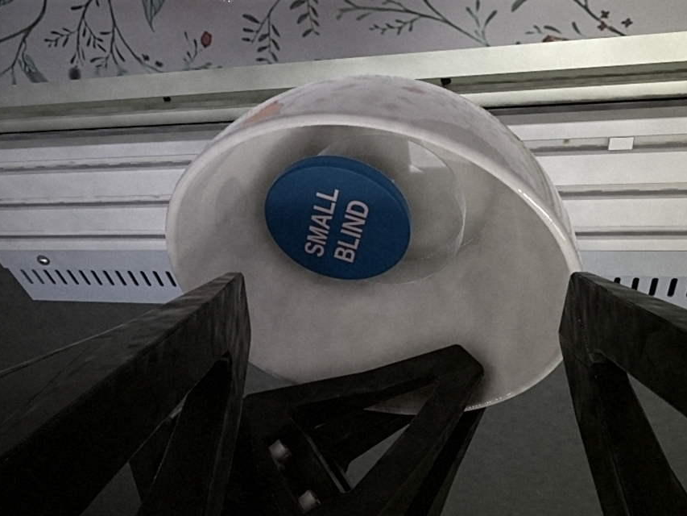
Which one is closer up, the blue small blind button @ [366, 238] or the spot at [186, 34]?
the blue small blind button @ [366, 238]
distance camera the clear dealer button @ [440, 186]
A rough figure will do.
roughly 7 inches
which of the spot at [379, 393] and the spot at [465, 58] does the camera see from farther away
the spot at [465, 58]
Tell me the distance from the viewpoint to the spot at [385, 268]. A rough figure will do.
roughly 8 inches
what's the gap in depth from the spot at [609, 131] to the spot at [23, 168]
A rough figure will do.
roughly 5 inches
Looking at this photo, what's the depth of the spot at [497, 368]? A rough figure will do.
roughly 8 inches
